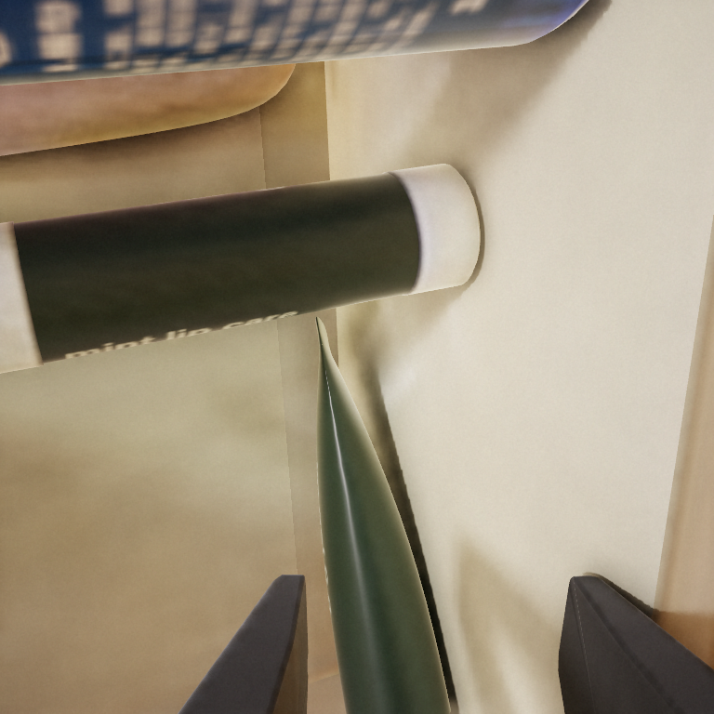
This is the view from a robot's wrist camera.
Question: How long is the lip balm stick at (229,262) in reality in m? Roughly is fine.
Answer: around 0.05 metres

Question: Of the small dark green tube at (377,598) and the lip balm stick at (229,262), which lies nearer to the camera?
Answer: The nearer one is the lip balm stick.

